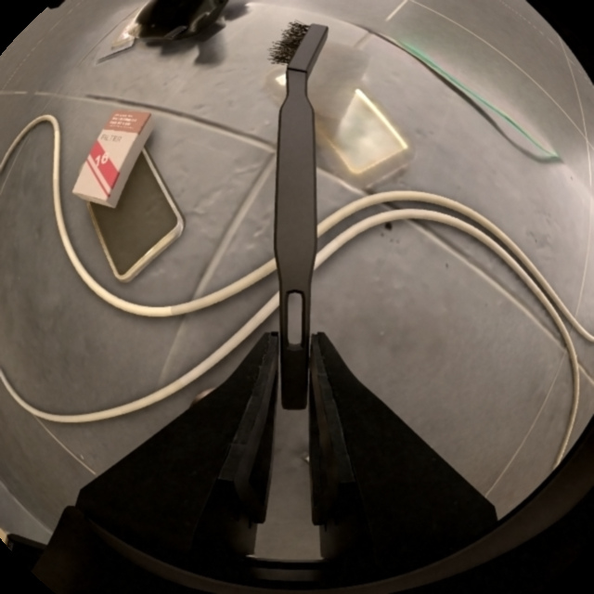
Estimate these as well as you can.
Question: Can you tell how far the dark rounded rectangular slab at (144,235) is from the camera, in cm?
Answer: Somewhere near 21.7 cm.

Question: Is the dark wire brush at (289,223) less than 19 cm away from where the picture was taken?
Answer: Yes.

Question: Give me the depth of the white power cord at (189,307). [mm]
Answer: The white power cord at (189,307) sits about 211 mm away.

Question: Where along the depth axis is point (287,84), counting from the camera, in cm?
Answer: Close to 9.1 cm.

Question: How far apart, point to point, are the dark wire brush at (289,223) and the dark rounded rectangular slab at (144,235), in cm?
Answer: About 19.1 cm, straight-line.

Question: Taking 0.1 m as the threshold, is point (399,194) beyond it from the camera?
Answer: Yes.

